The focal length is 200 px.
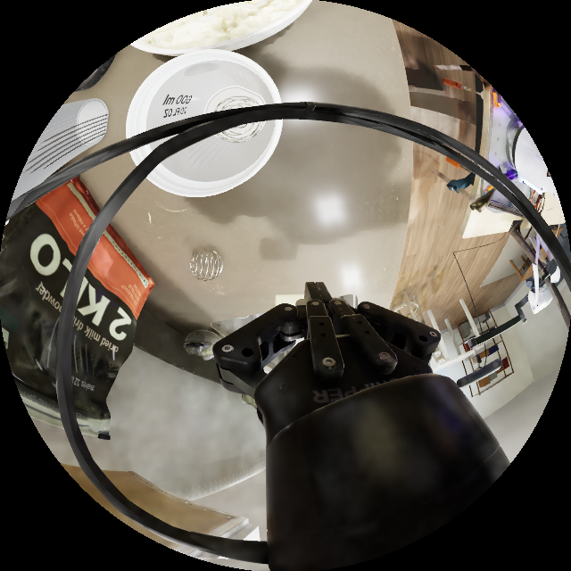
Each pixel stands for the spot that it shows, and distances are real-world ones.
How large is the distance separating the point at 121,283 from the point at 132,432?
36.3 centimetres

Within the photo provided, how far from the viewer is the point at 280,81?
0.412 feet

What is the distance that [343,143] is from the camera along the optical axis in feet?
0.60

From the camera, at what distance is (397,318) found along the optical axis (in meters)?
0.11

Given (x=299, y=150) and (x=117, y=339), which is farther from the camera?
(x=117, y=339)

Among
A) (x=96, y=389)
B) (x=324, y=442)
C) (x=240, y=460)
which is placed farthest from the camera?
(x=240, y=460)

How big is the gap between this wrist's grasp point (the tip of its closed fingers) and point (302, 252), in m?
0.16

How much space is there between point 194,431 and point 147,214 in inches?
24.63

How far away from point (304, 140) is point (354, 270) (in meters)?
0.25

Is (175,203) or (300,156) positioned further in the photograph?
(175,203)

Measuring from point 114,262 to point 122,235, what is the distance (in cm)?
5.5

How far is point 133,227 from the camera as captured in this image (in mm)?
247

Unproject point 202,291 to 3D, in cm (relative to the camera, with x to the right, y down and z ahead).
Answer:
(-17.2, 1.2, 38.9)

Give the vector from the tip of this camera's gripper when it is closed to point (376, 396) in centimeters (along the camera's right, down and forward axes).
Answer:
(-0.4, 1.9, -13.5)

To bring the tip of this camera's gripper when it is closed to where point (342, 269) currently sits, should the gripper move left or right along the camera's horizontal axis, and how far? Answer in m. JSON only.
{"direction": "right", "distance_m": 0.082}

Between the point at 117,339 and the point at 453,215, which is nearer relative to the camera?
the point at 117,339

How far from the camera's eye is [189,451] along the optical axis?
40.7 centimetres

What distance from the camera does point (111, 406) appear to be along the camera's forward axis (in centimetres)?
25.6

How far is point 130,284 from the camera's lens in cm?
26.5

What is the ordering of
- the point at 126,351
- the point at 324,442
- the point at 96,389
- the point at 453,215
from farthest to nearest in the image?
the point at 453,215, the point at 126,351, the point at 96,389, the point at 324,442

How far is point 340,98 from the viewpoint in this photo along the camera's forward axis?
0.460 ft

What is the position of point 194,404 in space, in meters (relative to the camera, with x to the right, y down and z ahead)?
(-0.300, 0.391, 0.521)

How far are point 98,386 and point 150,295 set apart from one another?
252mm

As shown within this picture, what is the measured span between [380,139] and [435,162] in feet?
4.48

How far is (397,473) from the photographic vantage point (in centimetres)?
1.9

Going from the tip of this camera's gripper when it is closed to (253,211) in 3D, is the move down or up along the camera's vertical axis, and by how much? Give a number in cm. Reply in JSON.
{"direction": "up", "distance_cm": 10.8}

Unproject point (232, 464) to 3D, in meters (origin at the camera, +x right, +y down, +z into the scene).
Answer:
(-0.216, 0.728, 0.551)
